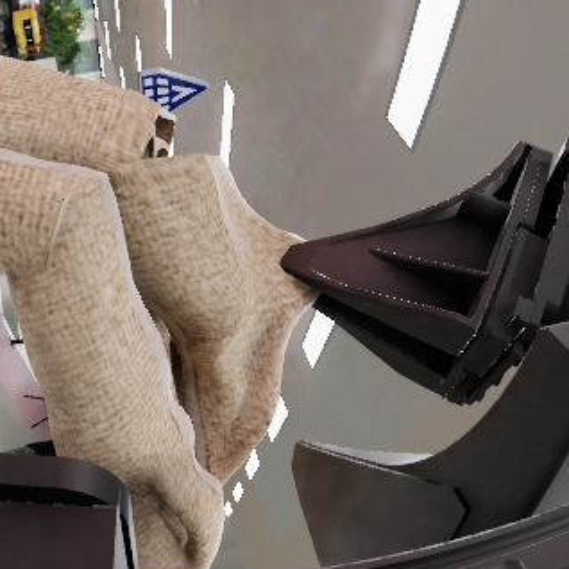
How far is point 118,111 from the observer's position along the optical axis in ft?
0.512

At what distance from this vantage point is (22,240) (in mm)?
116

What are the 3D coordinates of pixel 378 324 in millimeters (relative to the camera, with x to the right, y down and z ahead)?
(38, 17, 222)

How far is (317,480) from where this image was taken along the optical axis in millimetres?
137

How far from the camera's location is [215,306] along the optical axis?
17.6 cm

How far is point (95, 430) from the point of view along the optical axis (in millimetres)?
137

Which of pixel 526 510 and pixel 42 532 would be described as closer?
pixel 42 532

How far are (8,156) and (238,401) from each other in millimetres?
117

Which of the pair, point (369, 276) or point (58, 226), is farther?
point (369, 276)

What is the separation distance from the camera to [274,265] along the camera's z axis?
215mm

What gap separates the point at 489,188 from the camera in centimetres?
22.3

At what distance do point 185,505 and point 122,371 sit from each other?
0.184ft

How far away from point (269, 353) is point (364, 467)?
0.101 metres

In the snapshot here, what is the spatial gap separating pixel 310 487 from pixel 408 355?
8.8cm

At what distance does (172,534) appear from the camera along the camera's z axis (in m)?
0.170

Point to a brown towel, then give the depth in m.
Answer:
[160,326], 0.181 m

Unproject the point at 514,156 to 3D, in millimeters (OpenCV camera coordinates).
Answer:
(100, -49, 222)

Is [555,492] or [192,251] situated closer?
[555,492]
